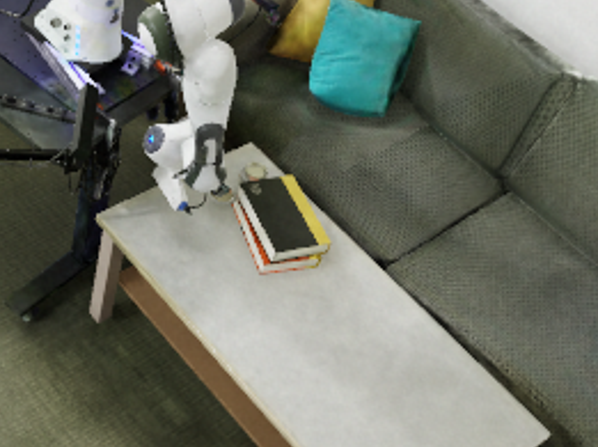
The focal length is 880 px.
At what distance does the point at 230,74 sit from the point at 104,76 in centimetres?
49.0

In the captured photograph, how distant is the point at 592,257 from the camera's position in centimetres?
271.6

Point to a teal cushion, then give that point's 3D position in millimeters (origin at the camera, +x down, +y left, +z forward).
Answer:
(351, 63), at (-462, -141, 2720)

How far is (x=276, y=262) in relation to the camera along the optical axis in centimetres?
227.3

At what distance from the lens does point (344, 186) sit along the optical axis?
2.64 m

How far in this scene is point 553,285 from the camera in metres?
2.63

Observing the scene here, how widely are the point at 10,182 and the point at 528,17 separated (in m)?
1.67

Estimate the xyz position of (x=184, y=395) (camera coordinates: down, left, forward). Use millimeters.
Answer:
(493, 325, 2498)

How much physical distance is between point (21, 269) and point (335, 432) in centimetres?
114.7

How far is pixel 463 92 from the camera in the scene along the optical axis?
281.0cm

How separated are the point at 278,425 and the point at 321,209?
2.589 ft

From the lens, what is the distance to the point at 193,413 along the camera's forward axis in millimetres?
2467

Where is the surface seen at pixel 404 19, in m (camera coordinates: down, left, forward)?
(-0.597, -0.296, 2.810)

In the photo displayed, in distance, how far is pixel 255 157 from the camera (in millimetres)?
2569

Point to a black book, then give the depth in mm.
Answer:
(266,200), 2343 mm

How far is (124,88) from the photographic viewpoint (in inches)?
84.70

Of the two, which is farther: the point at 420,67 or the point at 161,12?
the point at 420,67

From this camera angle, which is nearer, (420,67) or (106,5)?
(106,5)

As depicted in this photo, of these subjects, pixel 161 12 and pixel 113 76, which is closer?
pixel 161 12
